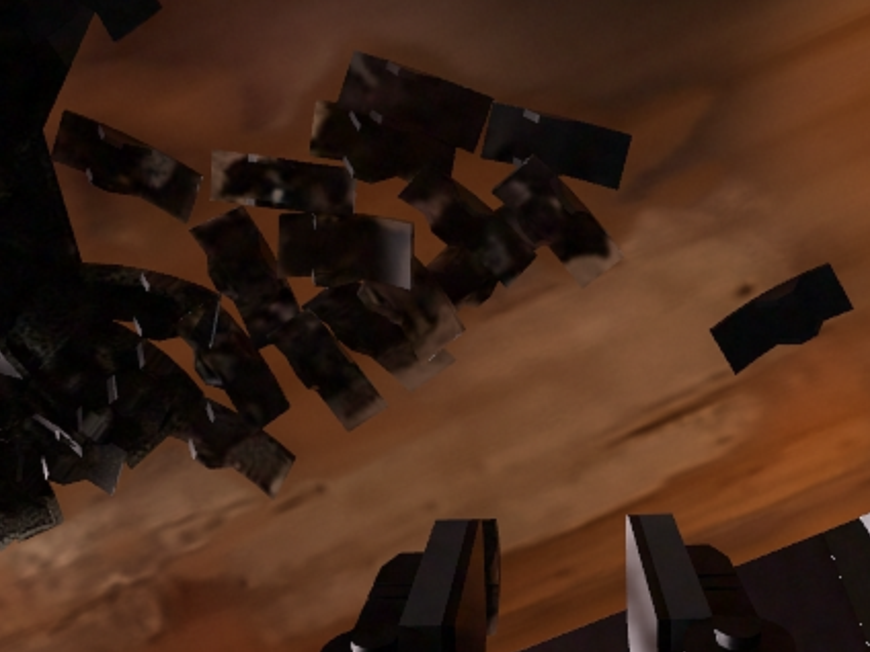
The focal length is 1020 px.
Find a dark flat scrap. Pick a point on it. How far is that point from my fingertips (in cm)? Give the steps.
Where the fingertips would meet: at (556, 596), depth ≈ 15.0 cm
Dark flat scrap: at (224, 437), depth ≈ 23.4 cm
Ahead = object depth - fingertip depth = 23.4 - 15.0 = 8.4 cm
Right of the fingertips ≈ -7.6 cm
Down from the fingertips ≈ -1.0 cm
Distance = sqrt(ahead^2 + right^2 + down^2) = sqrt(8.4^2 + (-7.6)^2 + (-1.0)^2) = 11.4 cm
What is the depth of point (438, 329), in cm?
21.6
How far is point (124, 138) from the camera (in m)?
0.213
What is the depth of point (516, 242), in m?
0.216
